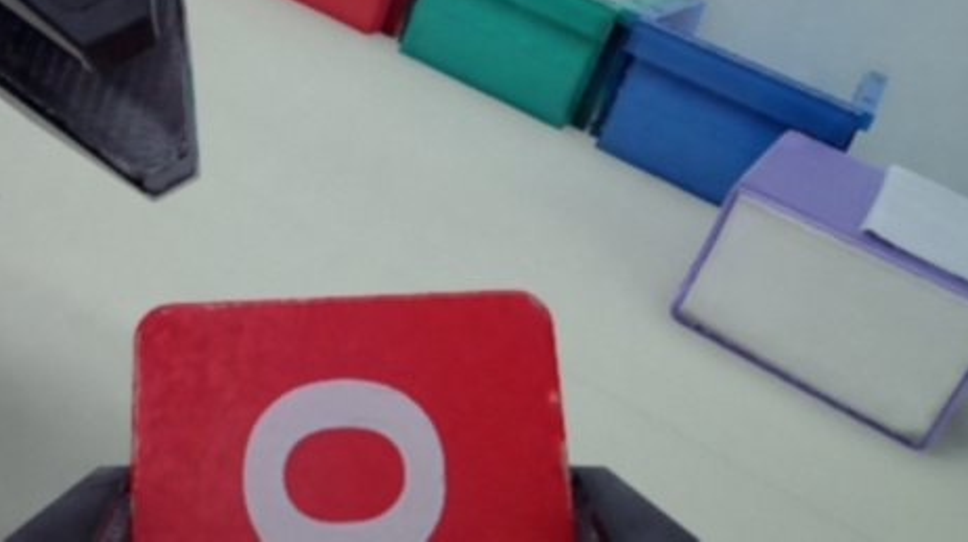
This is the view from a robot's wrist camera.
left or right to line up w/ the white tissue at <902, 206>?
Right
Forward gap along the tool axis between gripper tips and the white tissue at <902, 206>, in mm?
303 millimeters
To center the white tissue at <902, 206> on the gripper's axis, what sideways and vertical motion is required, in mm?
Right by 213 millimeters and down by 166 millimeters
